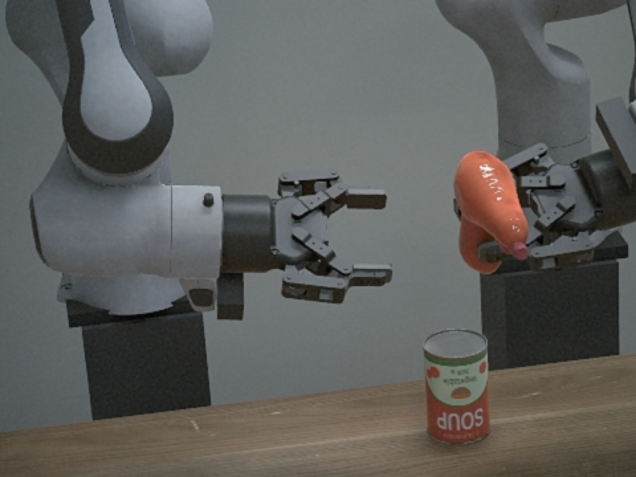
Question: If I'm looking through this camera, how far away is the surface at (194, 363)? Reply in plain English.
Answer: 2.60 meters from the camera.

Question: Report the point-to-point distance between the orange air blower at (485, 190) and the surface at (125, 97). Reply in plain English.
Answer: Straight line: 0.34 meters.

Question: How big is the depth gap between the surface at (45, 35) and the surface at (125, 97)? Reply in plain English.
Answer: That's about 0.49 meters.

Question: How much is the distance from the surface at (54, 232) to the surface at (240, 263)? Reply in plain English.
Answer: Somewhere around 0.18 meters.

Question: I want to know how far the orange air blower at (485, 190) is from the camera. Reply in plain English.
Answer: Its depth is about 2.03 meters.

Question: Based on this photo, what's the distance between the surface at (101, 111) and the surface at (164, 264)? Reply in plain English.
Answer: Close to 0.17 meters.

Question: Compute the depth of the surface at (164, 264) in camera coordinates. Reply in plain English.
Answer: The camera is 2.07 meters from the surface at (164, 264).

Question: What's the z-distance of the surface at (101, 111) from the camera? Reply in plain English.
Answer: 1.98 meters, roughly.

